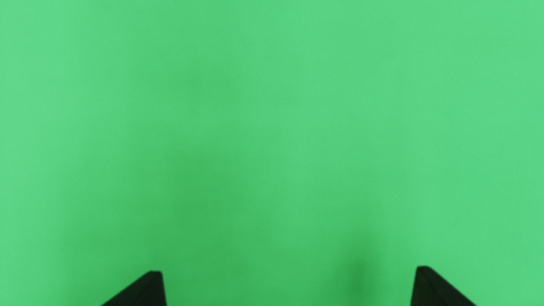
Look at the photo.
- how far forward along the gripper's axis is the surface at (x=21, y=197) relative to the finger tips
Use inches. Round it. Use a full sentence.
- Only counting the approach direction, the surface at (x=21, y=197) is forward of the fingertip plane by 2 inches.
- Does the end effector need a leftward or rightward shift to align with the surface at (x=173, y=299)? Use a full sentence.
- With respect to the fingers, the surface at (x=173, y=299) is located on the left.
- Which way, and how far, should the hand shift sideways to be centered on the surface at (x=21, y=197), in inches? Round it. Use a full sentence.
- The off-center distance of the surface at (x=21, y=197) from the gripper centerline is 4 inches to the left.
